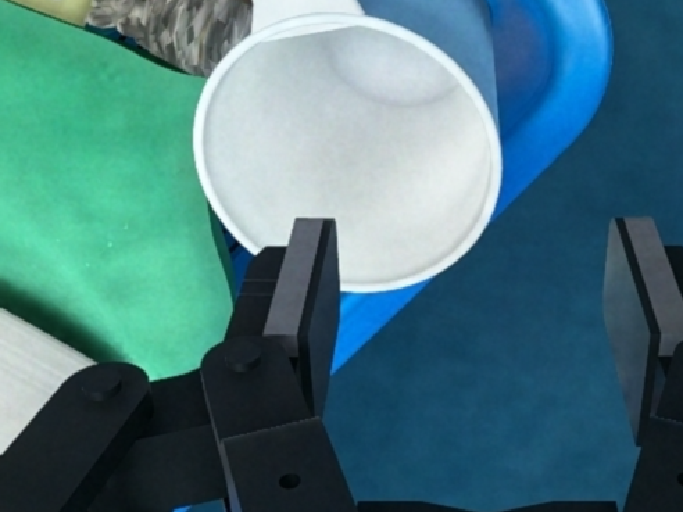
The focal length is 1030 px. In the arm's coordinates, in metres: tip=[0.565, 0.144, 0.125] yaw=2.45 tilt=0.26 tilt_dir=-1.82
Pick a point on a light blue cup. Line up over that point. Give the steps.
Light blue cup: at (319, 104)
Spot straight below the gripper: (500, 165)
Gap right in the picture ≈ -0.065 m
Gap up in the picture ≈ 0.000 m
Picture right, in the arm's axes = (cos(yaw), sin(yaw)) = (cos(2.45), sin(2.45)) = (-0.770, 0.638)
Picture up, in the arm's axes = (-sin(yaw), cos(yaw)) = (-0.638, -0.770)
Move = gap right × picture right + gap up × picture up = -0.065 × (-0.770, 0.638) + 0.000 × (-0.638, -0.770) = (0.050, -0.041) m
Goal = tip + move = (0.565, 0.144) + (0.050, -0.041) = (0.615, 0.103) m
Distance to move = √(0.050² + (-0.041)²) = 0.065 m
Lined up to begin with (within 0.02 m)? 0.065 ≥ 0.02, so no
